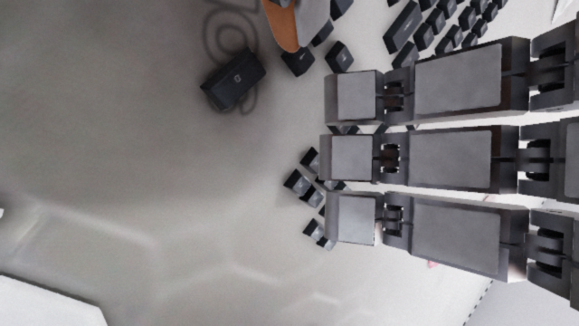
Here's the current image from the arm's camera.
distance between the zero keycap located at (x=223, y=81) and the spot at pixel (x=46, y=314) = 0.152 m
less depth (the spot at pixel (x=249, y=313) vs the spot at pixel (x=42, y=21)) = the spot at pixel (x=42, y=21)
the spot at pixel (x=46, y=314) distance from viewpoint = 0.113 m
true distance the spot at pixel (x=487, y=179) to the spot at pixel (x=548, y=263) = 0.038 m
true distance the spot at pixel (x=42, y=21) to the spot at pixel (x=523, y=276) = 0.224 m
distance from the spot at pixel (x=249, y=313) to the spot at pixel (x=102, y=47) = 0.218 m
